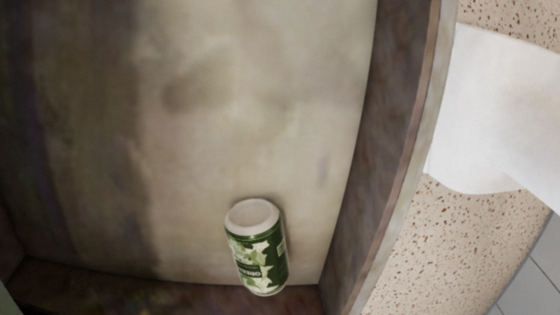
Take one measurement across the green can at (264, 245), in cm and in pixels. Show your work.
Physical span ≈ 6.3 cm
Opposite edges: (231, 251), (285, 242)
Span in pixels = √((285 - 231)² + (251 - 242)²) = 55 px
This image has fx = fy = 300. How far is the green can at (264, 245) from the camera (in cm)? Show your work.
Depth = focal length · physical span / span in pixels = 300 · 6.3 / 55 = 34.4 cm
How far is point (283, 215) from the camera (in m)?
0.370
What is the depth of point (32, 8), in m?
0.258
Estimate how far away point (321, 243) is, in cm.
39.3
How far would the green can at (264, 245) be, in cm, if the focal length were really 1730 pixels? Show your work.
Depth = focal length · physical span / span in pixels = 1730 · 6.3 / 55 = 198.2 cm
